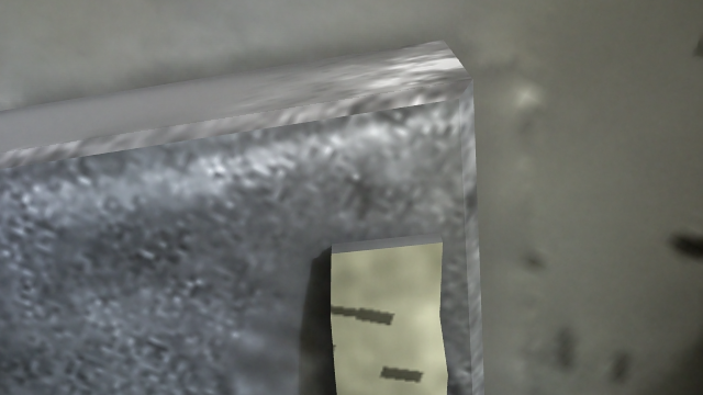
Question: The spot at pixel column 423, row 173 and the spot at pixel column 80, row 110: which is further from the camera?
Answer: spot at pixel column 80, row 110

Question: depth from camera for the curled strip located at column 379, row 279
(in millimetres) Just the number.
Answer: 91

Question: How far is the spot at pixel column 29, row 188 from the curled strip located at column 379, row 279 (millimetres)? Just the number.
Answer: 51

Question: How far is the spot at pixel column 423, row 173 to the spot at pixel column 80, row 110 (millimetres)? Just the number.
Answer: 60

